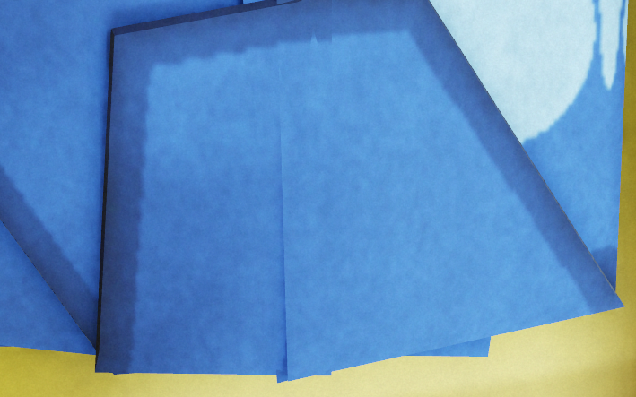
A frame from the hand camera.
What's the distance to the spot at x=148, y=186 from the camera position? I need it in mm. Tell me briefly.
Depth: 164 mm.
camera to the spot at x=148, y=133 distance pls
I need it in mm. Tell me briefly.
About 160 mm from the camera.
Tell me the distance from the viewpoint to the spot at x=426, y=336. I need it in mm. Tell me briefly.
183 mm.
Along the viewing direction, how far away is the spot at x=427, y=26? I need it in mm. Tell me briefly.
163 mm.
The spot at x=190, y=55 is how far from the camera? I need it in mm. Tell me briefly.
Somewhere near 155 mm.
